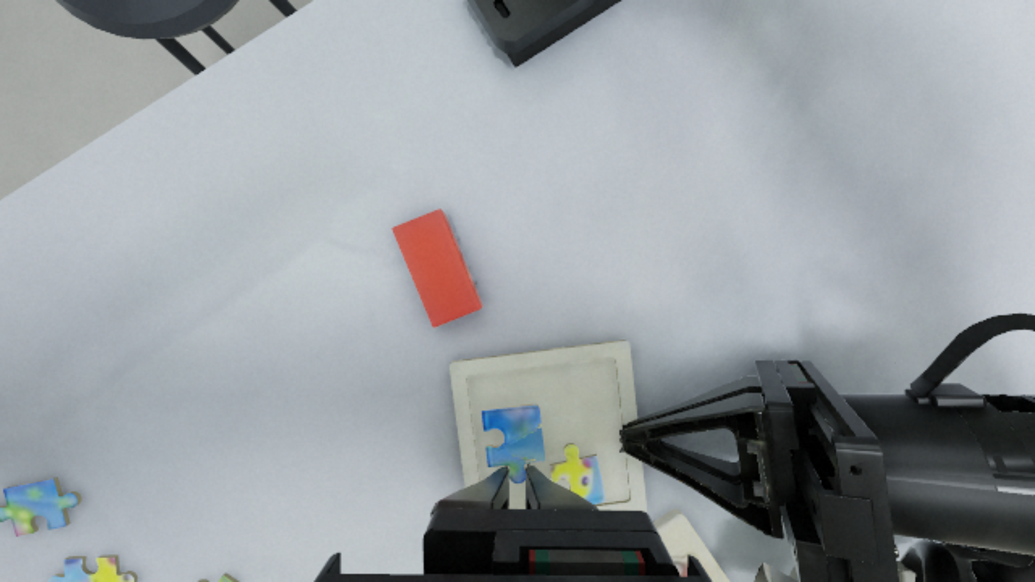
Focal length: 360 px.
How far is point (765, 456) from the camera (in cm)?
16.0
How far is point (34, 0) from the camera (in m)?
0.888
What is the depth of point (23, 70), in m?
0.895
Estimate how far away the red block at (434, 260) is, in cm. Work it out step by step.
True size ≈ 6.0 cm
Edges: (417, 217), (458, 318)
Size in the image = √((458 − 417)² + (318 − 217)²) = 109 px
Depth = focal length × true size / size in the image = 360 × 6.0 / 109 = 19.8 cm
